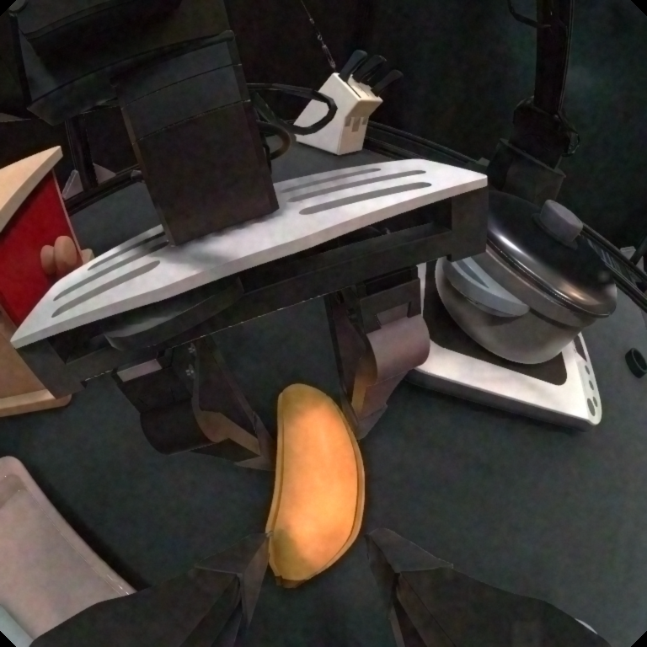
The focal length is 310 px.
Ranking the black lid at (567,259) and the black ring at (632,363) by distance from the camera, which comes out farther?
That's the black ring.
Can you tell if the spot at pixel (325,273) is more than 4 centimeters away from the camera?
yep
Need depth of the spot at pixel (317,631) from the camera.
Maybe 8.8 centimeters.
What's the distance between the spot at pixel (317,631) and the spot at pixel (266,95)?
Roughly 65.5 centimeters in a straight line.
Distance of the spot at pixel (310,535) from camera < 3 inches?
nope
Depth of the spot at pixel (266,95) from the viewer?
Around 43.8 centimeters.
